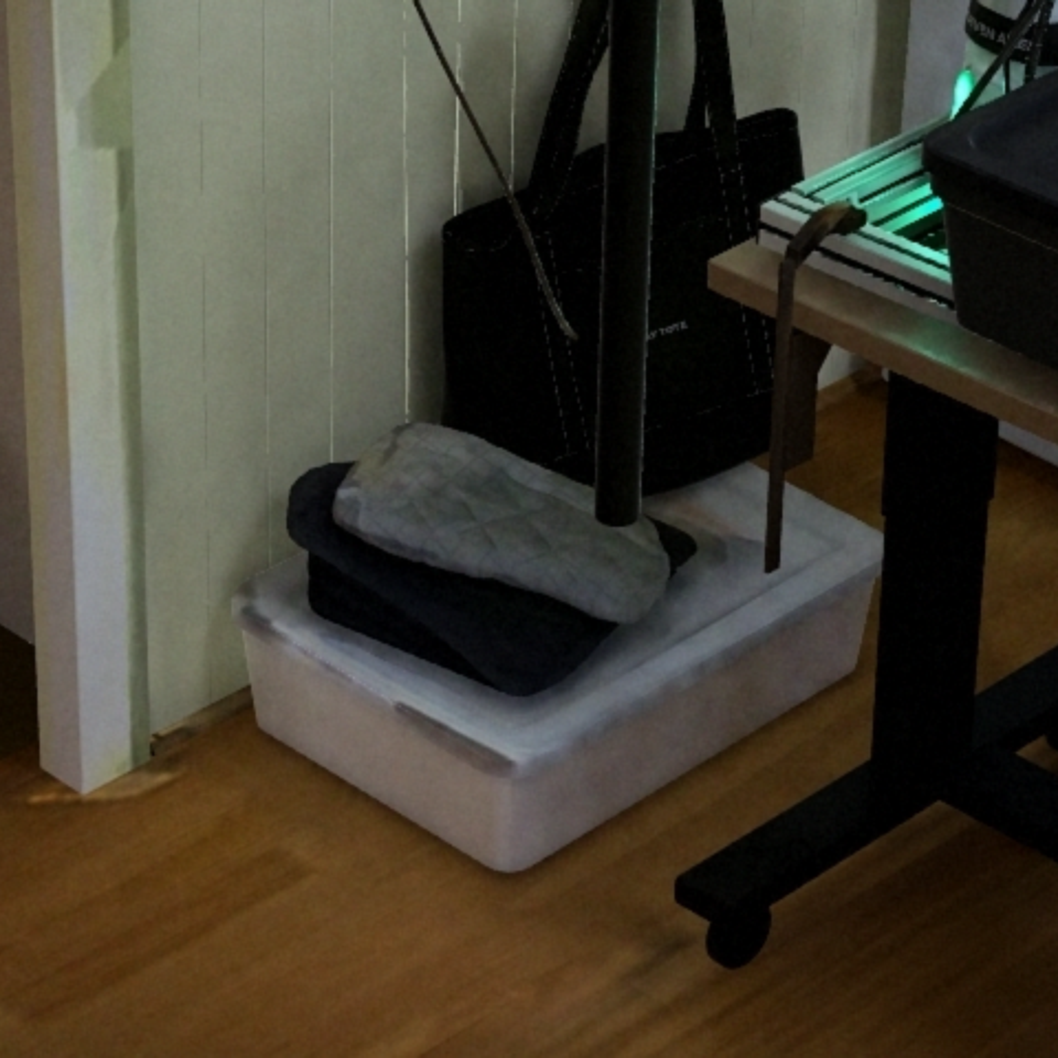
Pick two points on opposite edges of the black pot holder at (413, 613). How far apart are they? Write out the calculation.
True size ~ 32.2 cm
Edge pixels: (286, 508), (565, 678)
Size in the image = sqrt((565 - 286)**2 + (678 - 508)**2) = 327 px
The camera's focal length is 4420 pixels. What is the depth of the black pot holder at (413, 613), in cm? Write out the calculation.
Distance = focal length * true size / size in the image = 4420 * 32.2 / 327 = 435.2 cm
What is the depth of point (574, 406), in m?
4.435
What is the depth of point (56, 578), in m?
4.200
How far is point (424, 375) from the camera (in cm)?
446.2
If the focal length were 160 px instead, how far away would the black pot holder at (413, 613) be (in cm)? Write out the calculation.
Distance = focal length * true size / size in the image = 160 * 32.2 / 327 = 15.8 cm
